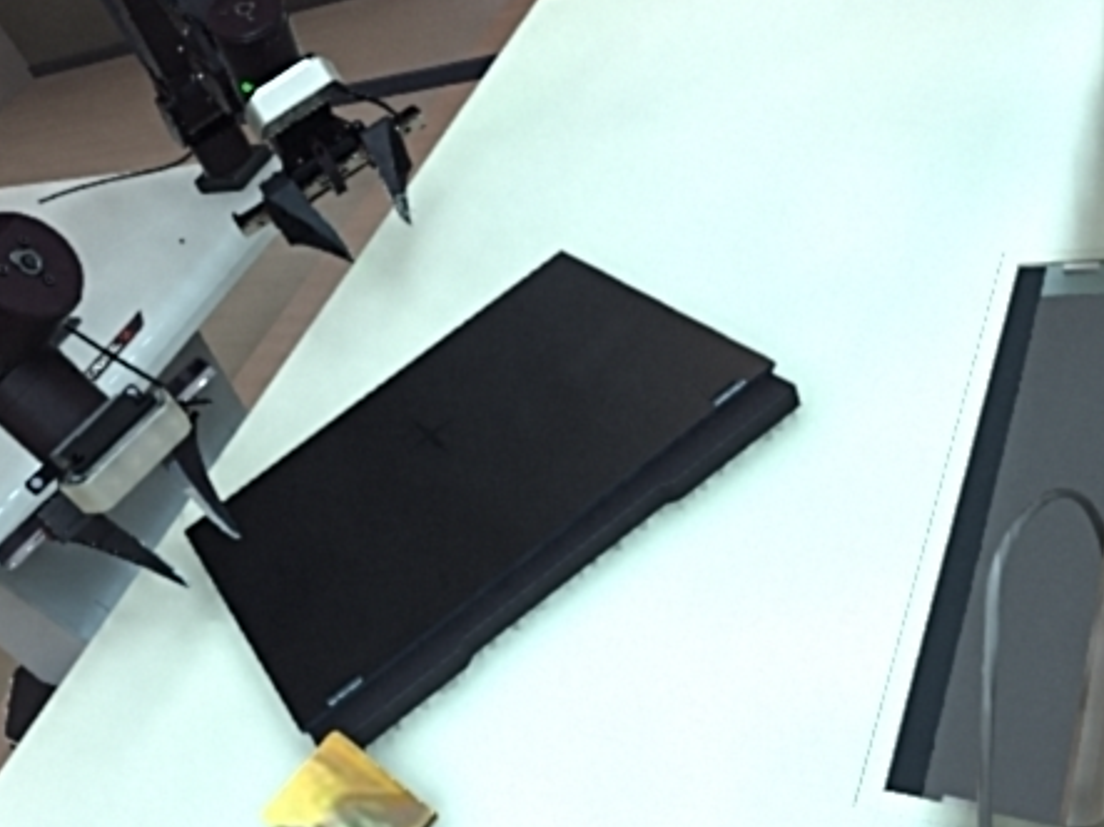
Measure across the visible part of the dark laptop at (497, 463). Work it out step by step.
True size ≈ 35.5 cm
Edge pixels: (254, 654), (687, 315)
Apparent size = √((687 − 254)² + (654 − 315)²) = 550 px
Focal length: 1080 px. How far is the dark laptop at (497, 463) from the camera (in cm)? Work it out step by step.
Distance = focal length × true size ÷ apparent size = 1080 × 35.5 ÷ 550 = 69.7 cm
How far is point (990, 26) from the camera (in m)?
0.832
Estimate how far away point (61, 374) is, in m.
0.622
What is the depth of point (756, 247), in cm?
77.4
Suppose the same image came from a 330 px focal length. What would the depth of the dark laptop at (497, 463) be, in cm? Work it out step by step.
Distance = focal length × true size ÷ apparent size = 330 × 35.5 ÷ 550 = 21.3 cm
